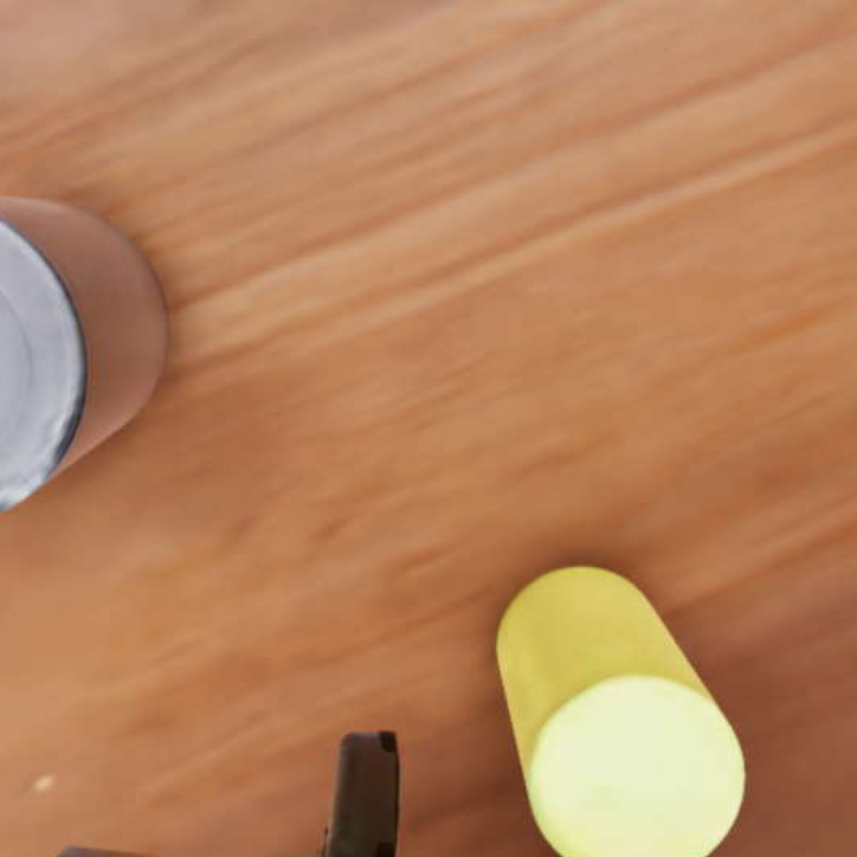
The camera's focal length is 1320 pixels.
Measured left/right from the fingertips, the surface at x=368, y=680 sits 0.036 metres to the left.
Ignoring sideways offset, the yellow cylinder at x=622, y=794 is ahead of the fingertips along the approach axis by 0.011 metres.
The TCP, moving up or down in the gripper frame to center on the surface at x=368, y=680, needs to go 0.012 metres down.
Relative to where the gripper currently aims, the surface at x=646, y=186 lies 0.012 metres to the right and 0.075 metres up.
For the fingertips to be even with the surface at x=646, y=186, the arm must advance 0.073 metres.
